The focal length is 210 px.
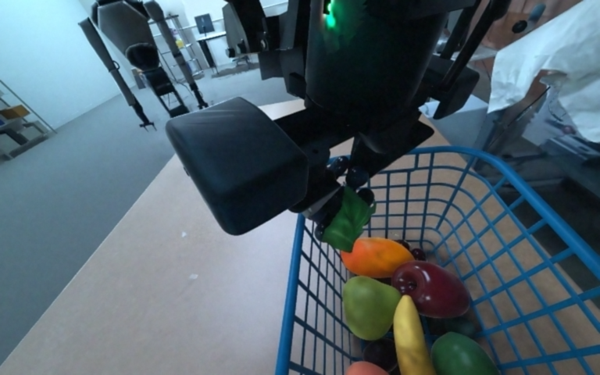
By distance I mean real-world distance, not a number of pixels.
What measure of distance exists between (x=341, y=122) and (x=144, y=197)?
741 mm

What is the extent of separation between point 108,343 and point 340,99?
0.52 metres

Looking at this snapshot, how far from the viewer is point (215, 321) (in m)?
0.35

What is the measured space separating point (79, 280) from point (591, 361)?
84.5cm

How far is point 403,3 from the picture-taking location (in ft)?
0.20

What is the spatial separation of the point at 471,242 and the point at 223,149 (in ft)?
1.10

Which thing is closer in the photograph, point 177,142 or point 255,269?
point 177,142

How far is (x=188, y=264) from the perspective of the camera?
0.44m

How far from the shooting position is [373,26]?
7.2cm

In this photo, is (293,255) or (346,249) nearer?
(346,249)

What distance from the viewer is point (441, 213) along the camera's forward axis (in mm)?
412

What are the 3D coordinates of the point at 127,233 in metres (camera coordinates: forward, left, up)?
(0.542, 0.443, -0.118)

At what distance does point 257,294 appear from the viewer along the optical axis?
366 millimetres

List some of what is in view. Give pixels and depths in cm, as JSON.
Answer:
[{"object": "yellow banana", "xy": [408, 327], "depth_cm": 23.5}, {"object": "black grapes", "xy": [344, 223], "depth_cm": 16.3}, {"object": "green pear", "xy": [367, 308], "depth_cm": 25.5}, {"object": "dark red fruit", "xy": [448, 298], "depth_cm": 24.8}, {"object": "blue plastic basket", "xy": [586, 258], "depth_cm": 16.2}]

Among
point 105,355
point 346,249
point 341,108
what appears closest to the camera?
point 341,108

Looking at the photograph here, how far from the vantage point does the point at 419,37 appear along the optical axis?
75 millimetres

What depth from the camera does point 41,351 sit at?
0.36 meters

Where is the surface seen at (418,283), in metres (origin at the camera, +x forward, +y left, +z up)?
(0.268, -0.150, -0.122)
